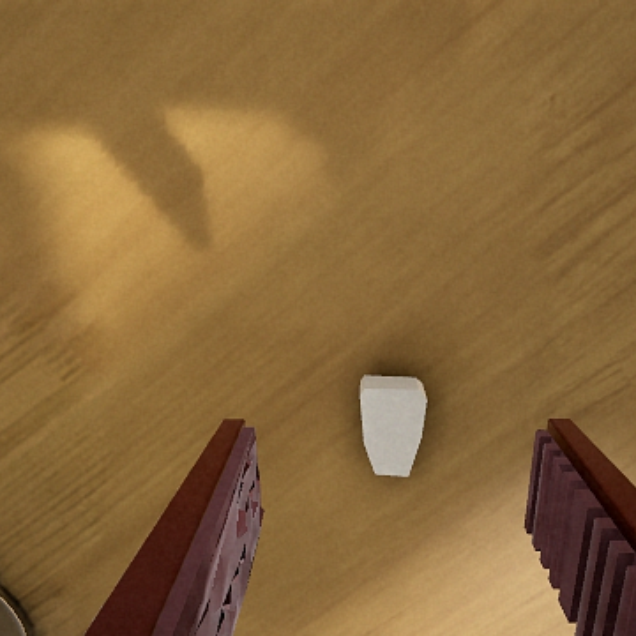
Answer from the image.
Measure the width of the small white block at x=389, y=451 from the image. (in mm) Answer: Roughly 20 millimetres.
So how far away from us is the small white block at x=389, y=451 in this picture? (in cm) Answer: Roughly 15.9 centimetres.
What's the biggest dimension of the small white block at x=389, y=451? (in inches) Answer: Roughly 1.3 inches.
